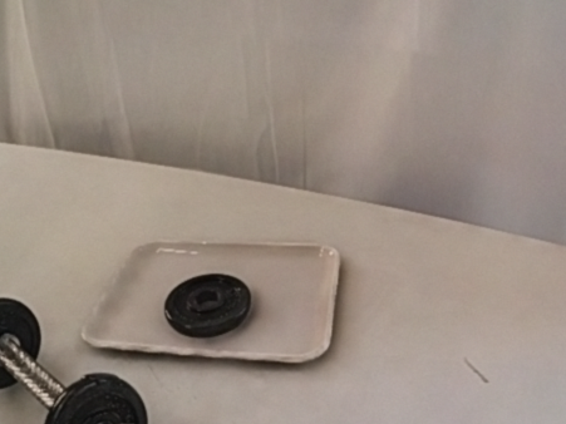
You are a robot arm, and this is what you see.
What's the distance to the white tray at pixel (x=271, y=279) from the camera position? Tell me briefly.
The depth is 585 mm.
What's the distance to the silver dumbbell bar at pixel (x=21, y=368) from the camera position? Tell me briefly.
The depth is 406 mm.
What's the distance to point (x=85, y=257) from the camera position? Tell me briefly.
The depth is 664 mm.
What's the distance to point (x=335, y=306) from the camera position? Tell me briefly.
The depth is 540 mm.
